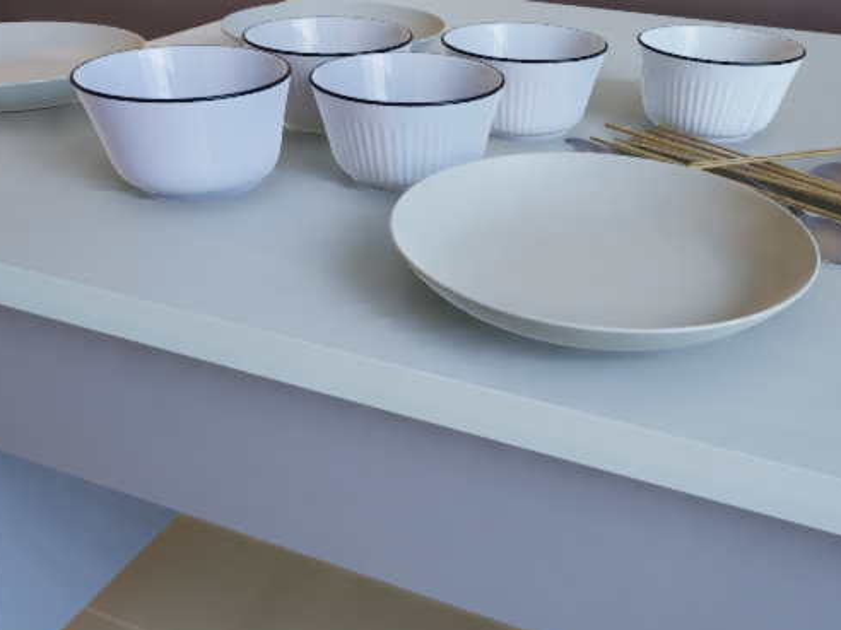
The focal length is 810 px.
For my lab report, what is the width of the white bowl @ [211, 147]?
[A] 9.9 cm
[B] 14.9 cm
[A] 9.9 cm

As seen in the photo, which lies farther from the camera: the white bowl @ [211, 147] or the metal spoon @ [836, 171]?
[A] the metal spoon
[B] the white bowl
[A] the metal spoon

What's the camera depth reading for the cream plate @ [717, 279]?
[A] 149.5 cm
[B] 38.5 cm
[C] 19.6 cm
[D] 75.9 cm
[B] 38.5 cm

